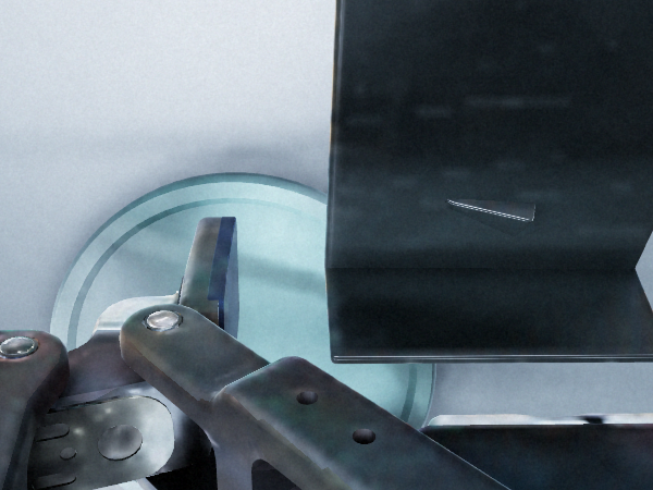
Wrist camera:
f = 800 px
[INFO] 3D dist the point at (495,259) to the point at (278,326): 10.0 centimetres
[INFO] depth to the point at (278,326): 23.8 centimetres
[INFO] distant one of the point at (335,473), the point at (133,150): The point at (133,150)
